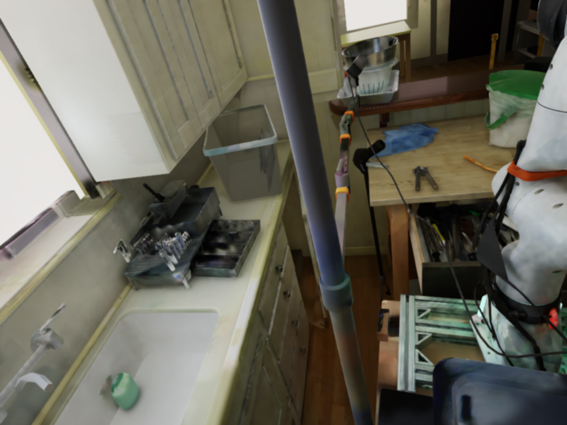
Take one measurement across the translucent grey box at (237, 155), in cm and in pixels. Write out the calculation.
True size ≈ 25.3 cm
Opposite edges: (210, 161), (276, 147)
Apparent size = √((276 − 210)² + (161 − 147)²) = 67 px
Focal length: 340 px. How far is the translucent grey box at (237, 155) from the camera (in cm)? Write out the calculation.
Distance from the camera = focal length × true size / apparent size = 340 × 25.3 / 67 = 128.4 cm
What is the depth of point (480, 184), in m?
1.174
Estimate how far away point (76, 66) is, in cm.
83.1
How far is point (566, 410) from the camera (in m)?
0.540
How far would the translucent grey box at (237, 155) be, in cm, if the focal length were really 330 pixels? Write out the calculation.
Distance from the camera = focal length × true size / apparent size = 330 × 25.3 / 67 = 124.6 cm
